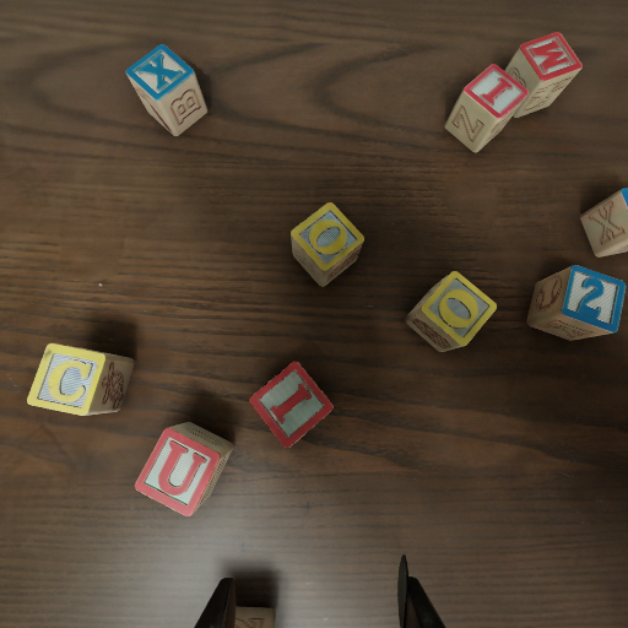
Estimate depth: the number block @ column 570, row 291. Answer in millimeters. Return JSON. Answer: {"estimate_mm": 181}
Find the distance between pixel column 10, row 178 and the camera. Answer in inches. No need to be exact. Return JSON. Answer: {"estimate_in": 9}
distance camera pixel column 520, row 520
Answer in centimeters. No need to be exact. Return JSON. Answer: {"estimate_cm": 18}
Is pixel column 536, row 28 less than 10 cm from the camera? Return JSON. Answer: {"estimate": false}
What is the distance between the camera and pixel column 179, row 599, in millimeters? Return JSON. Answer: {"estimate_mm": 174}
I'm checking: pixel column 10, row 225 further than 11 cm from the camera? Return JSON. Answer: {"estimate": true}
